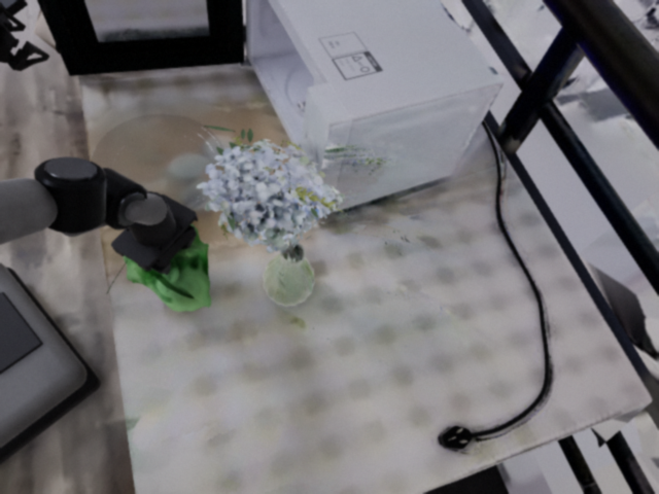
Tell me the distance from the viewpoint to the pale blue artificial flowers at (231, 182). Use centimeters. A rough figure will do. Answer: Approximately 54 cm
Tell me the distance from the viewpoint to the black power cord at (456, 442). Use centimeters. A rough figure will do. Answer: Approximately 74 cm
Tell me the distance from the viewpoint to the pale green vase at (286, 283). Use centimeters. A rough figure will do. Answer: Approximately 75 cm
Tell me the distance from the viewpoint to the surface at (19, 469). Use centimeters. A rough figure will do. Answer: Approximately 131 cm
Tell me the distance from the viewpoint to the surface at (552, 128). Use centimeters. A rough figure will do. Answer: Approximately 108 cm
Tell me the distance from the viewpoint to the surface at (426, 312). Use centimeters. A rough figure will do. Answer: Approximately 85 cm
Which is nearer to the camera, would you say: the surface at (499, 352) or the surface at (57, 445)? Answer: The surface at (499, 352)
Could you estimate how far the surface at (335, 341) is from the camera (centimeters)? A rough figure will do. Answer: Approximately 80 cm
